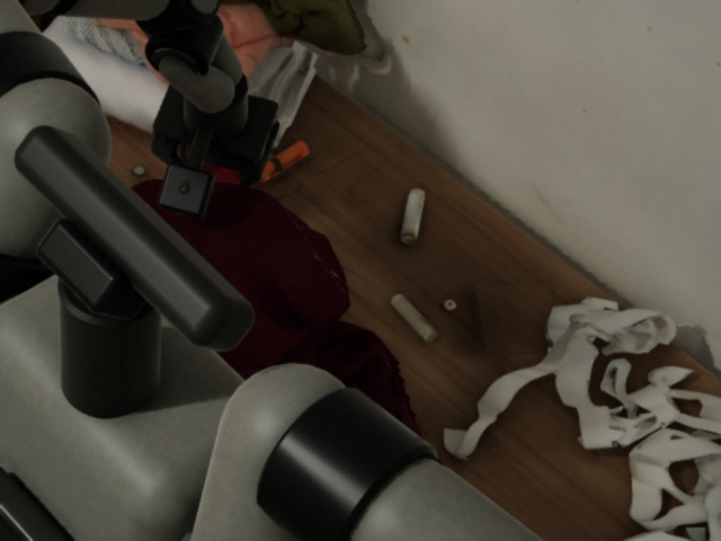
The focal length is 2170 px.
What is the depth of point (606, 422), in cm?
188.7
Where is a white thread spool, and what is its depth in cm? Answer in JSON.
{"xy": [410, 223], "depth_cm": 202.8}
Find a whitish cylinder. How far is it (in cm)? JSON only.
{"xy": [414, 321], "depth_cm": 195.7}
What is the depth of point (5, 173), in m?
1.34
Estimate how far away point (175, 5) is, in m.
1.80
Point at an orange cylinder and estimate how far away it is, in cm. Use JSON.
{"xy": [296, 150], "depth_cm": 207.5}
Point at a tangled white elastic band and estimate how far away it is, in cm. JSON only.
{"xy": [582, 321], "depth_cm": 195.5}
